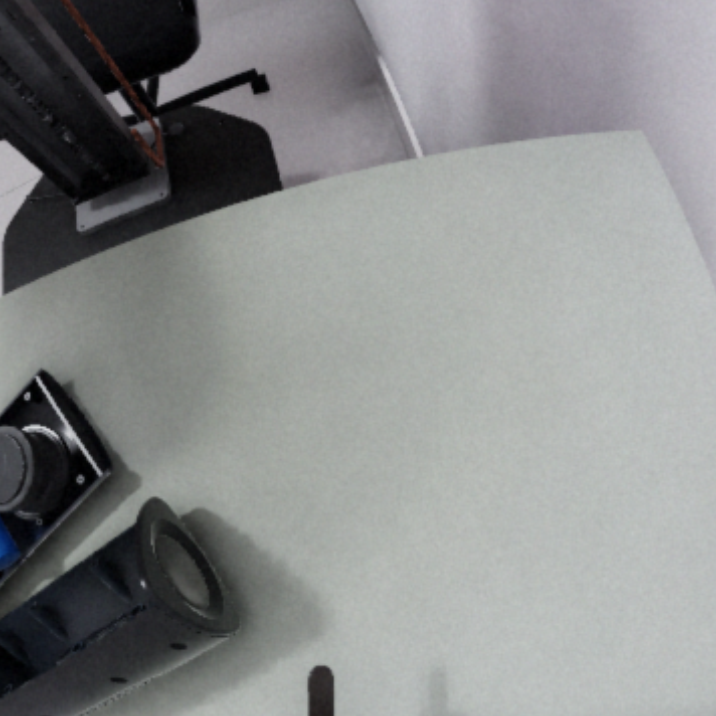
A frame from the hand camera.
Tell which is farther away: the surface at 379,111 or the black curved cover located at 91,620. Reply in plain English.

The surface at 379,111 is farther.

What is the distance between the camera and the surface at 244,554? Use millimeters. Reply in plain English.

That's 240 mm.

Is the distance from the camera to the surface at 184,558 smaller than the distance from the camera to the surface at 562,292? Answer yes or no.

yes

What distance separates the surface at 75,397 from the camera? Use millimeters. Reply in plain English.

Roughly 269 mm.

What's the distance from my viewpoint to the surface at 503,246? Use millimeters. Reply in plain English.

272 mm.

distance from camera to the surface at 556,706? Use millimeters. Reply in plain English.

Its depth is about 209 mm.

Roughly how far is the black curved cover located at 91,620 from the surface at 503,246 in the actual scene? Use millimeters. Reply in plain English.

approx 287 mm

